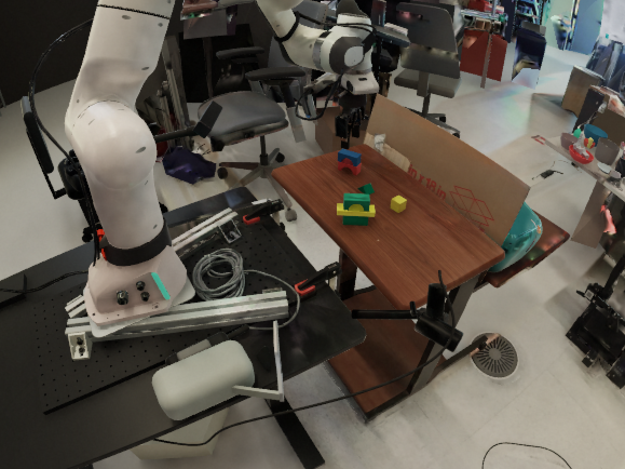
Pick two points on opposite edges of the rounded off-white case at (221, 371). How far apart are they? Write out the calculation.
True size ≈ 21.8 cm
Opposite edges: (152, 384), (280, 361)
Size in the image = √((280 − 152)² + (384 − 361)²) = 130 px
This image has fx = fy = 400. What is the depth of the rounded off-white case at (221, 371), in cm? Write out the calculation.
Depth = focal length × true size / size in the image = 400 × 21.8 / 130 = 67.1 cm
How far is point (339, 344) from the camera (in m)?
0.745
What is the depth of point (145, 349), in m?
0.737
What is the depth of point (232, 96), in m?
2.001
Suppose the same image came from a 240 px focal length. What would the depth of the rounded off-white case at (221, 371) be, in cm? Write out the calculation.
Depth = focal length × true size / size in the image = 240 × 21.8 / 130 = 40.2 cm
